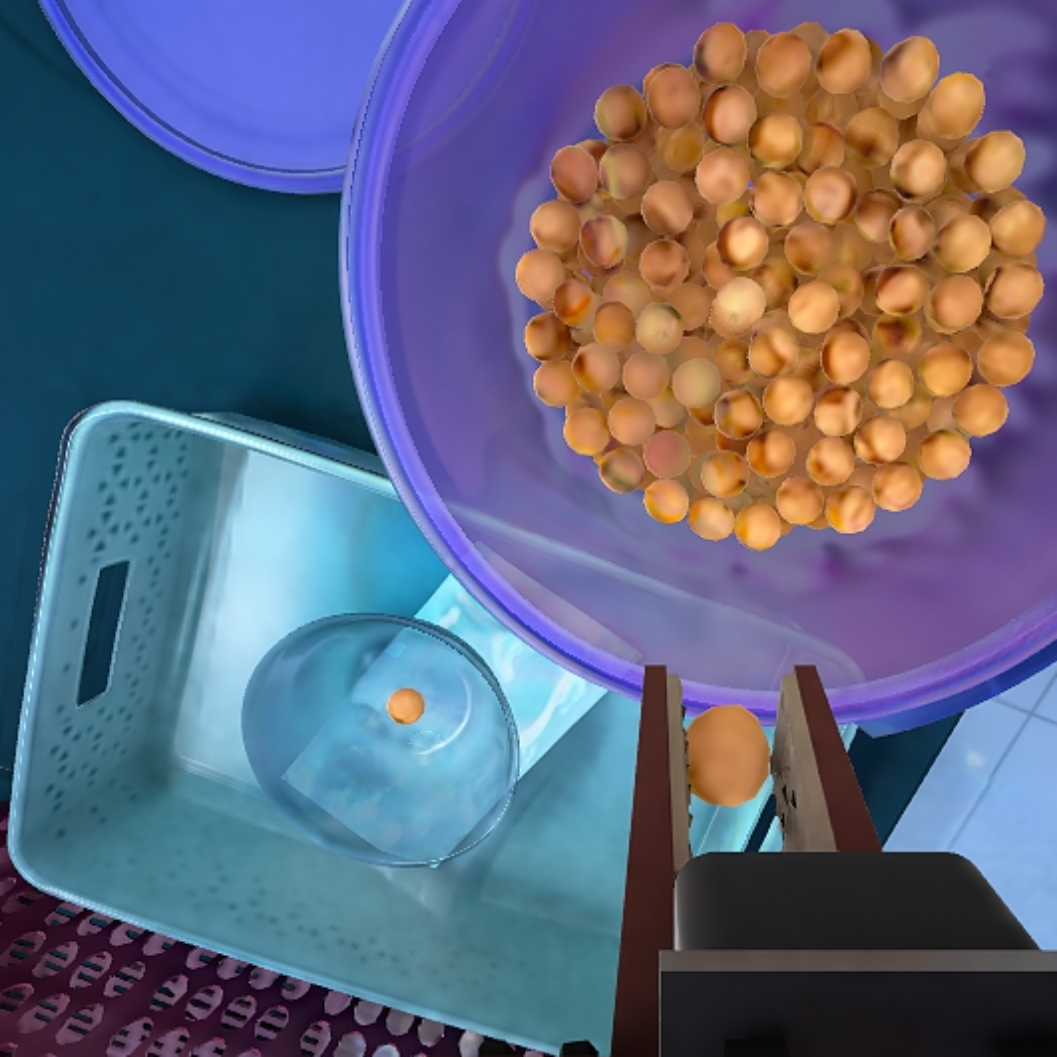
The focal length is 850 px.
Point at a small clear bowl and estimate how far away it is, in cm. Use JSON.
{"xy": [315, 781], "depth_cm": 39.9}
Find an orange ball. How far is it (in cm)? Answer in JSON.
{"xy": [717, 739], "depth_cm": 14.1}
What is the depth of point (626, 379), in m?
0.302
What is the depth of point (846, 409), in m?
0.288
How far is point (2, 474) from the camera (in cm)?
40.3
